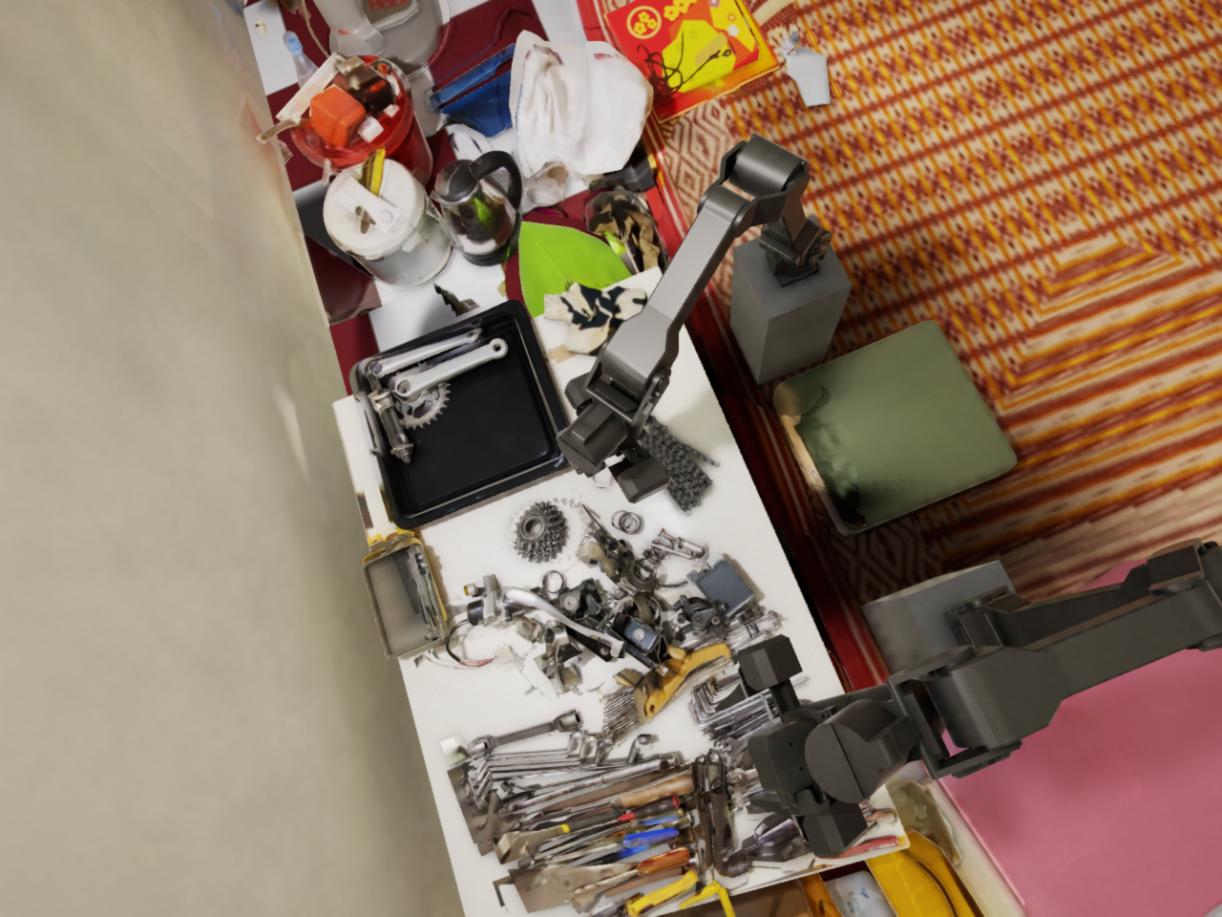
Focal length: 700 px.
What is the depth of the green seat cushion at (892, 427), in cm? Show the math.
Physical size ≈ 32.9 cm
Edge pixels: (804, 465), (977, 391)
Size in the image = √((977 − 804)² + (465 − 391)²) = 188 px
Distance = focal length × physical size / size in the image = 700 × 32.9 / 188 = 122.5 cm
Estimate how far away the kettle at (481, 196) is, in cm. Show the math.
Physical size ≈ 22.4 cm
Edge pixels: (461, 158), (513, 254)
Size in the image = √((513 − 461)² + (254 − 158)²) = 109 px
Distance = focal length × physical size / size in the image = 700 × 22.4 / 109 = 143.9 cm
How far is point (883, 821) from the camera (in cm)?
91.5
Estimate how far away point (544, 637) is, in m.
0.968
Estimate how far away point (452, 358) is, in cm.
116.3
